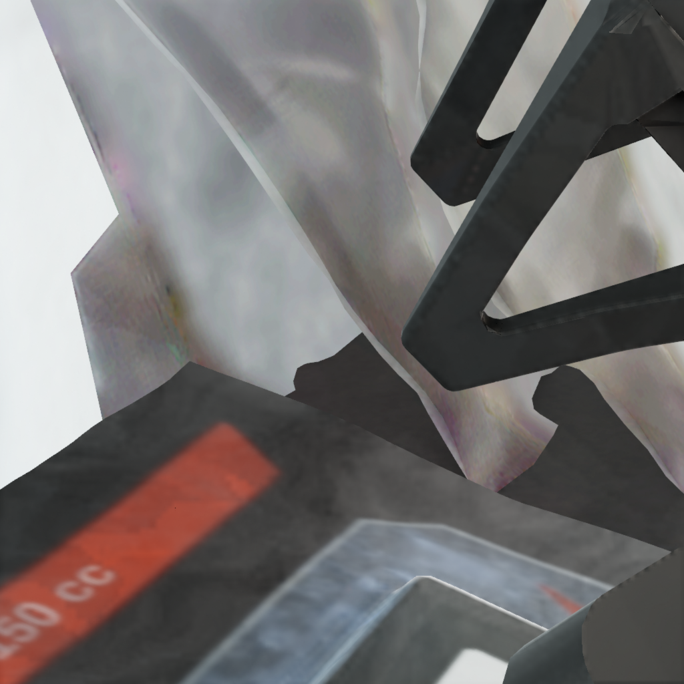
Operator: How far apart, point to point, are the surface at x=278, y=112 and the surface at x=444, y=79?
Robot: Approximately 1.7 inches
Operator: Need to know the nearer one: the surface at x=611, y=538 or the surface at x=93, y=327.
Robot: The surface at x=611, y=538
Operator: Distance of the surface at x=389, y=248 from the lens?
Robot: Approximately 21.2 inches
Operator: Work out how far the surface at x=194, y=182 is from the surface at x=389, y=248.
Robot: Approximately 3.8 inches
